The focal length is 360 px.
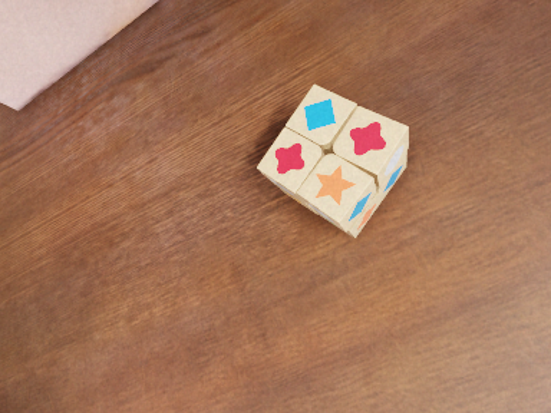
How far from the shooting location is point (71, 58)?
0.299 meters

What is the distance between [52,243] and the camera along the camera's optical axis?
272 mm

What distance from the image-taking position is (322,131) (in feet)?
0.552

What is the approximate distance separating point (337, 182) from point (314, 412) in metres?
0.121

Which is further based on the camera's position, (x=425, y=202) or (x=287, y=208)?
(x=287, y=208)

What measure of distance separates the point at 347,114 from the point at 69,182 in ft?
0.759

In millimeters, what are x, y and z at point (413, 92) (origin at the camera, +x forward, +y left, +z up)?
(211, -77, 64)

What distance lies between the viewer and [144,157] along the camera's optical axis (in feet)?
0.860

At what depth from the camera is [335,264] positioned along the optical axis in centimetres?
20.3

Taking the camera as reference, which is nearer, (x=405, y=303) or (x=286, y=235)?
(x=405, y=303)

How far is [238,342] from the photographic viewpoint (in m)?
0.210

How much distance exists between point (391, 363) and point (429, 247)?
0.201ft

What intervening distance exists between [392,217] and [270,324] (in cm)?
9.0

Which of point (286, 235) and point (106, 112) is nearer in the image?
point (286, 235)

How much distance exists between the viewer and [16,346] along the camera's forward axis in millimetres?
261

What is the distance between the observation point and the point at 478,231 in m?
0.186

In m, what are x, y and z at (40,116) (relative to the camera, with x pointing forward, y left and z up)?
(0.310, 0.212, 0.081)
